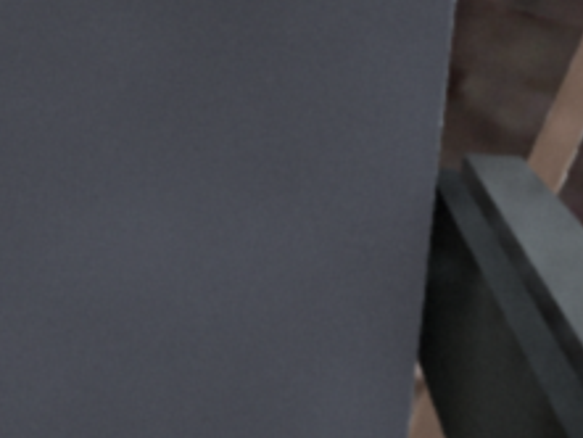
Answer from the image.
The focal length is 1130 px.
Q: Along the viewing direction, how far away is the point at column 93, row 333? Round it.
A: 0.08m
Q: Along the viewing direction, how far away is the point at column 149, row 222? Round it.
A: 0.07m
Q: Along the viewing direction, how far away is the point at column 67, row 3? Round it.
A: 0.07m
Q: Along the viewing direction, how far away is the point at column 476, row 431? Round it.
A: 0.07m
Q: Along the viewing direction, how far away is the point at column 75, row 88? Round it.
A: 0.07m
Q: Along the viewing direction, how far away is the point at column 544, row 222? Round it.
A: 0.07m
